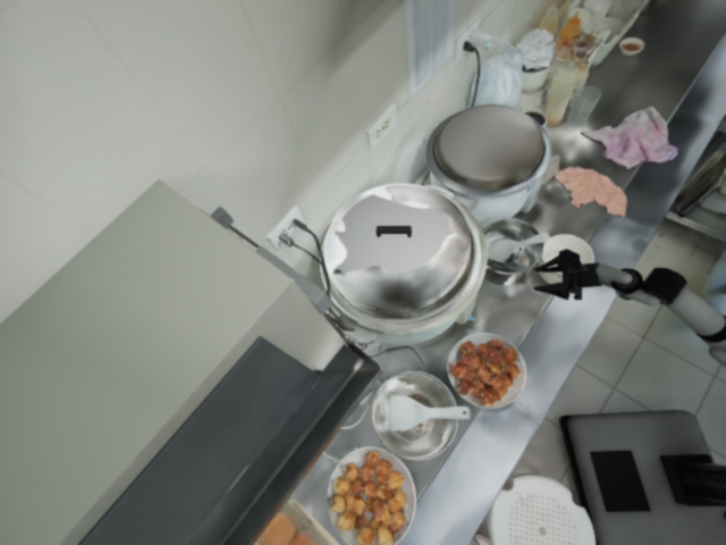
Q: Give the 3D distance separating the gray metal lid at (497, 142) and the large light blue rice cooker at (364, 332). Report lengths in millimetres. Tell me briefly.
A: Roughly 684 mm in a straight line.
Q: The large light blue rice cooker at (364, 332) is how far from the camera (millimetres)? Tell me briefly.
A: About 950 mm from the camera.
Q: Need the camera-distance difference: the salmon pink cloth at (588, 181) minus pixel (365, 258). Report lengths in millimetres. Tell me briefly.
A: About 329 mm.
